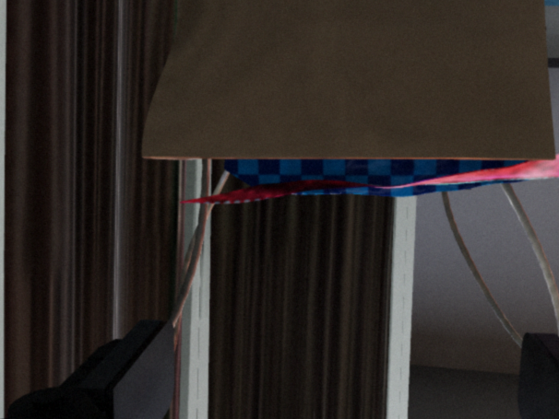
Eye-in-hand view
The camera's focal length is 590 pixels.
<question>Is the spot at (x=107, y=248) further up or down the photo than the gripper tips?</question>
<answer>Up.</answer>
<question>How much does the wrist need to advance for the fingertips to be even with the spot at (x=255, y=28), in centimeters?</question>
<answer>2.4 cm.</answer>
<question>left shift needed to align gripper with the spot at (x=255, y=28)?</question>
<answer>Yes.</answer>
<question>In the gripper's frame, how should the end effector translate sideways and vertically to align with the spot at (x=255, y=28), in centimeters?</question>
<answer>Left by 2.5 cm and up by 8.4 cm.</answer>
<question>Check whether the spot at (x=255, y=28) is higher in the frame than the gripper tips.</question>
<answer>Yes.</answer>
